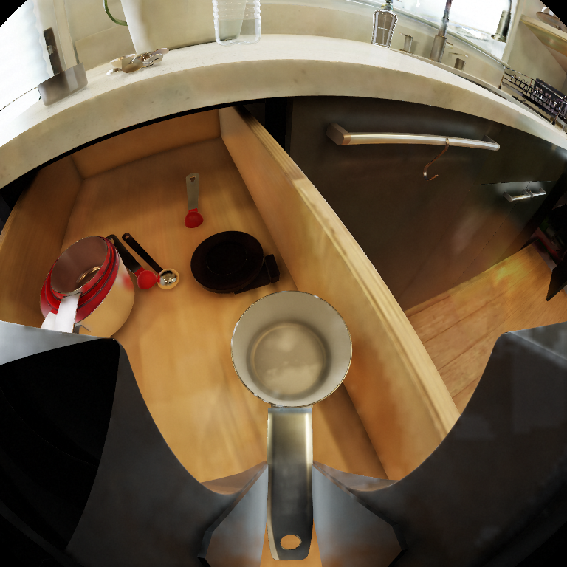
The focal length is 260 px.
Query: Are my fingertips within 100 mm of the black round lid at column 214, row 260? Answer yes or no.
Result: no
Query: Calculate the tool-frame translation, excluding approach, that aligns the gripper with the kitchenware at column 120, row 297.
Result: 125 mm to the left / 57 mm up
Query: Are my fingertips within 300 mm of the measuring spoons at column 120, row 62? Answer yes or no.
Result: no
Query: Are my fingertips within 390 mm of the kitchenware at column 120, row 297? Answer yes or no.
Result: yes
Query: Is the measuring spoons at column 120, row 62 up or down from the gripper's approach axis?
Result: up
